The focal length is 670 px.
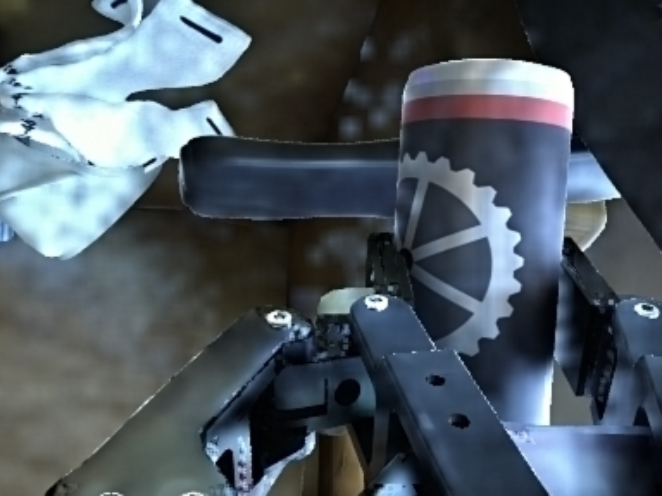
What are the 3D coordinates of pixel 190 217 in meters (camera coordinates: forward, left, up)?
(0.935, 0.195, 0.042)

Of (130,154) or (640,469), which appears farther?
(130,154)

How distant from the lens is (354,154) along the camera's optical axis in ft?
0.955

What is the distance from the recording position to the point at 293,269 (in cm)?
89.8

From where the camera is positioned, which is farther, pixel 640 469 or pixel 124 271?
pixel 124 271

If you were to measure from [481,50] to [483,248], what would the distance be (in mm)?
359

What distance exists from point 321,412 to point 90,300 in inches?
30.91

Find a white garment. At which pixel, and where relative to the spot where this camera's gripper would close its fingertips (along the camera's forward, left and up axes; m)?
(47,111), offset (0.413, 0.281, 0.126)

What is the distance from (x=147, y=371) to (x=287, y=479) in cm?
23.7

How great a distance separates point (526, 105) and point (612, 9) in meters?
0.205

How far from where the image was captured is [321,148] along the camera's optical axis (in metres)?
0.289

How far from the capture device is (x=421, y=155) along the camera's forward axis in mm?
149

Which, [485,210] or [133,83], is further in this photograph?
[133,83]

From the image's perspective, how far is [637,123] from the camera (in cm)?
29.0

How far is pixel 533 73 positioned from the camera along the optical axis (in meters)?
0.141

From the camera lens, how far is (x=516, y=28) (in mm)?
483

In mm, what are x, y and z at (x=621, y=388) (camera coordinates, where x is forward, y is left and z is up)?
(115, -49, -24)

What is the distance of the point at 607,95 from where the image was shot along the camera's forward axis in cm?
30.1
